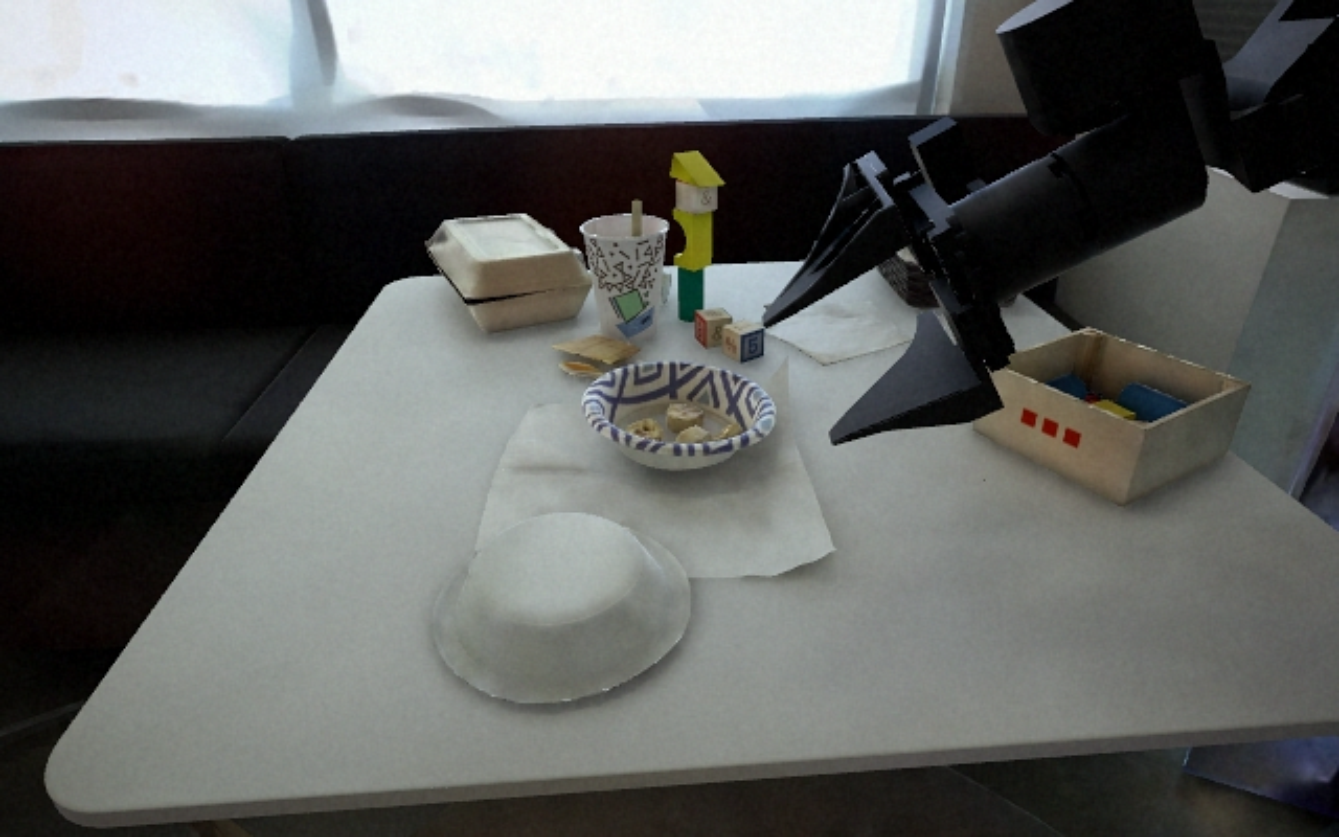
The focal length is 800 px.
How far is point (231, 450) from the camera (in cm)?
119.3
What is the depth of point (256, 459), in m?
1.198
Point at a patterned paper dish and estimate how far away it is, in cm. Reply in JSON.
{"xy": [601, 406], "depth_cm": 63.3}
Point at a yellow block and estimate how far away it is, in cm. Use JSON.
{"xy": [695, 260], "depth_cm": 83.8}
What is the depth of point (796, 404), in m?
0.705
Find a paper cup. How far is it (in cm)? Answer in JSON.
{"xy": [626, 260], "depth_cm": 77.9}
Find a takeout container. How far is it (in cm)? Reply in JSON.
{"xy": [515, 266], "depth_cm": 83.4}
